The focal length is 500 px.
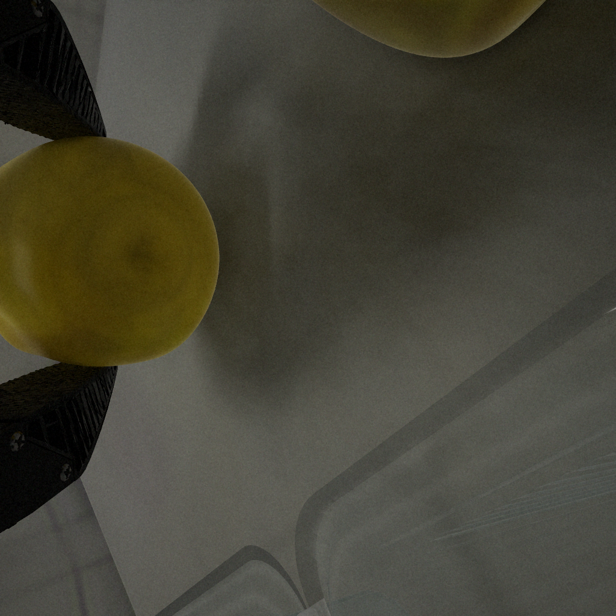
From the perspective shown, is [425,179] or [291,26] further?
[291,26]

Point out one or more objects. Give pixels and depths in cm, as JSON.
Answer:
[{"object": "round yellow produce", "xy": [109, 251], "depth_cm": 14.1}]

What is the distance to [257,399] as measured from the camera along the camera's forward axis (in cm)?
19.3

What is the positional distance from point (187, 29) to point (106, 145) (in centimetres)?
9.5

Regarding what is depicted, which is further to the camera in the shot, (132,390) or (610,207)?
(132,390)

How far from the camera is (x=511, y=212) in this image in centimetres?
11.2

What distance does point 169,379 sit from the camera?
0.25m

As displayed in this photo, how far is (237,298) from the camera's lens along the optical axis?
0.20 metres

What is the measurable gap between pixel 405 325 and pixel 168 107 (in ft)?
0.53

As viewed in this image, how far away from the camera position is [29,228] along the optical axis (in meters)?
0.13

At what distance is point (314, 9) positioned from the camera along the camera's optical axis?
154 millimetres

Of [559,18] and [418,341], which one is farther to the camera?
[418,341]

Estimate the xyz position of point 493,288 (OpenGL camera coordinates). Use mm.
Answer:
(44, 5, -116)

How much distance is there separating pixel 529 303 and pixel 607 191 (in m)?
0.03

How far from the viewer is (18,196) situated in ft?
0.44

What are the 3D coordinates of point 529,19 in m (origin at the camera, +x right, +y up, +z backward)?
(0.047, 0.062, -0.106)

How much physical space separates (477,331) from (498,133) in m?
0.05

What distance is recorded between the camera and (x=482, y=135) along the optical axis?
0.379 feet
